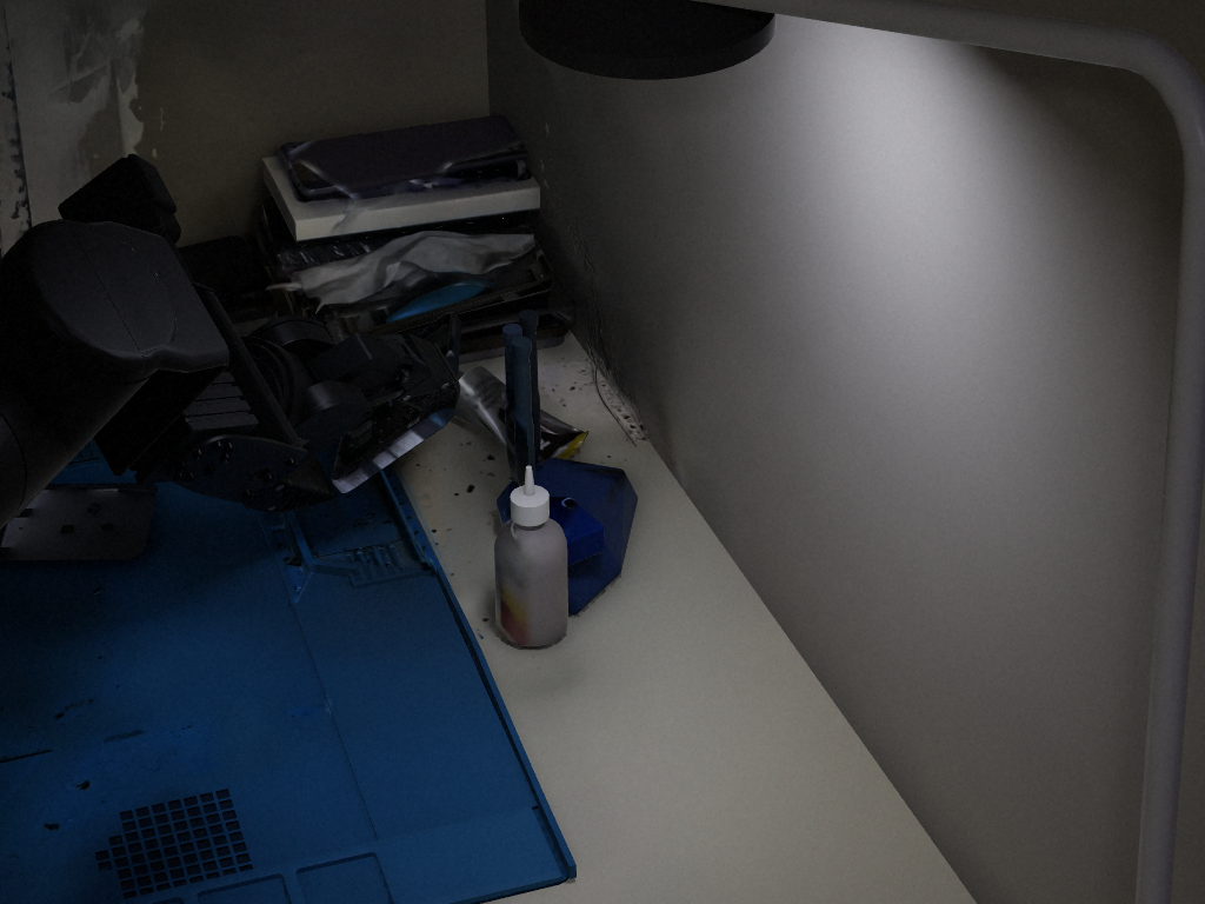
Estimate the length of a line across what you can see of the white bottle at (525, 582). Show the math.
Physical size ≈ 3.7 cm
Edges: (495, 583), (566, 581)
Size in pixels = √((566 − 495)² + (583 − 581)²) = 71 px
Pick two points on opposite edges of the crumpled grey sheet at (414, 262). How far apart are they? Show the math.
Physical size ≈ 15.7 cm
Edges: (282, 289), (534, 239)
Size in pixels = √((534 − 282)² + (289 − 239)²) = 257 px
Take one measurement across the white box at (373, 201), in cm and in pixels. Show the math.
Physical size ≈ 16.6 cm
Edges: (274, 200), (539, 205)
Size in pixels = √((539 − 274)² + (205 − 200)²) = 265 px
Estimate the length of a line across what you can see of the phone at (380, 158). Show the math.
Physical size ≈ 14.5 cm
Edges: (294, 172), (518, 138)
Size in pixels = √((518 − 294)² + (172 − 138)²) = 227 px
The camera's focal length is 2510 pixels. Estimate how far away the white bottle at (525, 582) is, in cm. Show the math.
Depth = focal length × physical size / size in pixels = 2510 × 3.7 / 71 = 130.8 cm
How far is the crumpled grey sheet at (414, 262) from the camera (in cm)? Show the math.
Depth = focal length × physical size / size in pixels = 2510 × 15.7 / 257 = 153.3 cm
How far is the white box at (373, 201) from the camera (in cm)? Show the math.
Depth = focal length × physical size / size in pixels = 2510 × 16.6 / 265 = 157.2 cm
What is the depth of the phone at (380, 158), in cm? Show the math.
Depth = focal length × physical size / size in pixels = 2510 × 14.5 / 227 = 160.3 cm
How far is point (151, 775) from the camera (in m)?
1.238
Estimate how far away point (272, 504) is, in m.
1.302
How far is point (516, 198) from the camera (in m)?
1.574
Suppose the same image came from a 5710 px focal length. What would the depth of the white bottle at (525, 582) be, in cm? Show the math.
Depth = focal length × physical size / size in pixels = 5710 × 3.7 / 71 = 297.6 cm
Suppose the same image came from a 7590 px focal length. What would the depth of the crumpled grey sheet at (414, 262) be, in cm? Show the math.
Depth = focal length × physical size / size in pixels = 7590 × 15.7 / 257 = 463.7 cm
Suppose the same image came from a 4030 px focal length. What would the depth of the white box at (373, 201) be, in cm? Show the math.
Depth = focal length × physical size / size in pixels = 4030 × 16.6 / 265 = 252.4 cm
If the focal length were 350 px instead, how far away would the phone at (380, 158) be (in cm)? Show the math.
Depth = focal length × physical size / size in pixels = 350 × 14.5 / 227 = 22.4 cm
